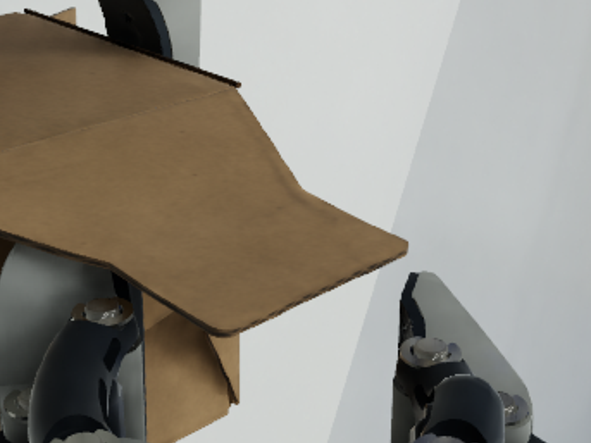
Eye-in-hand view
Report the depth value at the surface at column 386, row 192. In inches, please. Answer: 27.0in
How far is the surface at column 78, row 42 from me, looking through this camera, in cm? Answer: 24.8cm
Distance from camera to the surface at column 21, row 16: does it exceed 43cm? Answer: no
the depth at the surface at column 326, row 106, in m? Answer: 0.628m
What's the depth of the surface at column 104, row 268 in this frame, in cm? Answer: 16.3cm
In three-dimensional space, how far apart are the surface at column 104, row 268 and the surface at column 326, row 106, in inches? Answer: 18.6in
